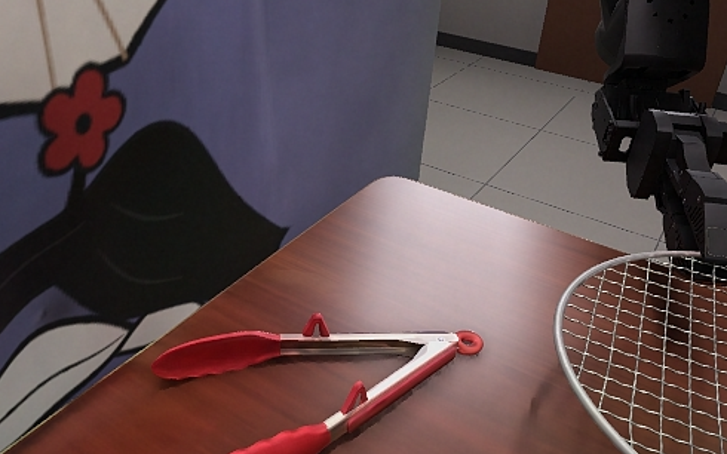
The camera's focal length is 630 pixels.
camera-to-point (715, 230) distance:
46 cm
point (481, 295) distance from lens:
57 cm
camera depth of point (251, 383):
47 cm
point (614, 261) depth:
45 cm
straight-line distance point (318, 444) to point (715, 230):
32 cm
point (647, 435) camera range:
45 cm
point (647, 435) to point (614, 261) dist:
12 cm
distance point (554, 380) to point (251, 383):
23 cm
